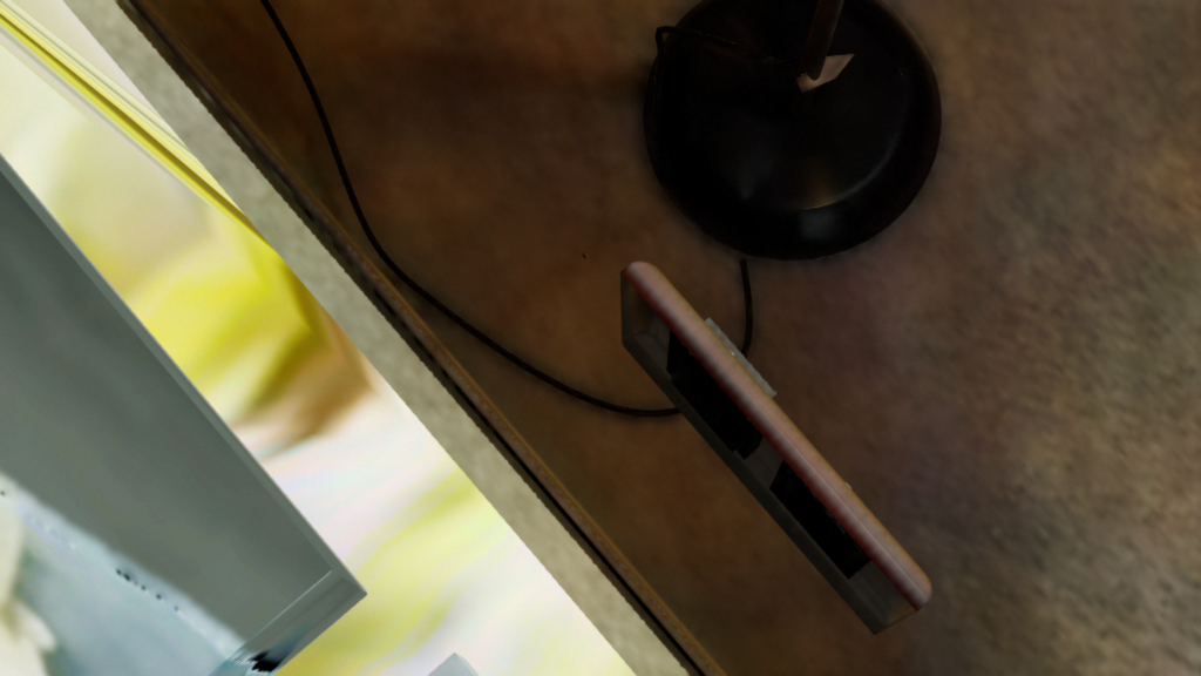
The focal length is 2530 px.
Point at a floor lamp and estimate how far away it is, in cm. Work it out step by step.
Pixel: (838, 137)
Endpoints: (644, 130), (940, 130)
Size in the image = 940 − 644 = 296 px
Physical size ≈ 22.7 cm
Distance from the camera = focal length × physical size / size in the image = 2530 × 22.7 / 296 = 194.0 cm
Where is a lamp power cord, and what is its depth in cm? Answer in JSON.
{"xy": [426, 297], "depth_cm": 192.4}
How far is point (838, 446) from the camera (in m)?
1.92
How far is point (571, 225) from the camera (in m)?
1.95
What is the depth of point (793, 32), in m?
1.92
